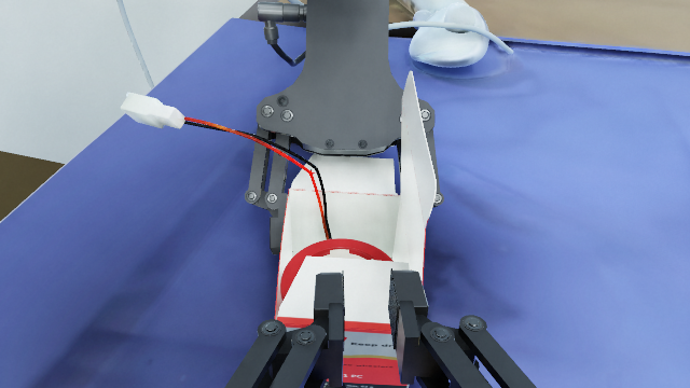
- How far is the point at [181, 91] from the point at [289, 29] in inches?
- ~5.4 in
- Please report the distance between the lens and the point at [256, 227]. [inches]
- It's 12.2 in away.
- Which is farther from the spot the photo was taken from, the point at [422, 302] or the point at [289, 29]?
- It's the point at [289, 29].
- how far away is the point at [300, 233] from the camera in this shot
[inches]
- Its depth is about 11.3 in.
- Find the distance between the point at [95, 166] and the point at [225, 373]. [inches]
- Roughly 7.2 in.
